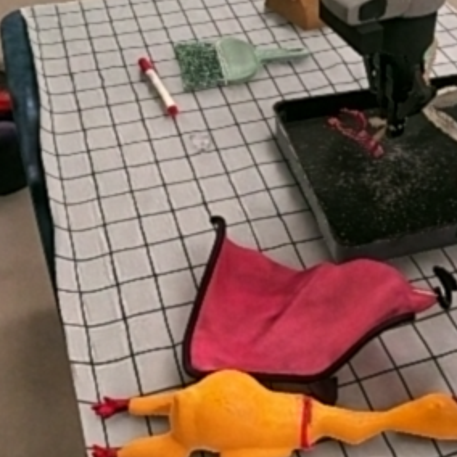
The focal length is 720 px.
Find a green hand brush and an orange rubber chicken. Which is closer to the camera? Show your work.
Green hand brush: at (240, 68), depth ≈ 102.3 cm
Orange rubber chicken: at (272, 433), depth ≈ 58.2 cm
Depths: 58.2 < 102.3
Closer to the camera: orange rubber chicken
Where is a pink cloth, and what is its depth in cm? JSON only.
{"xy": [248, 333], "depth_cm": 67.9}
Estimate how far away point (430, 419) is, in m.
0.599
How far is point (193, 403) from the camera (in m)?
0.575
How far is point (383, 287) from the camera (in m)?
0.637
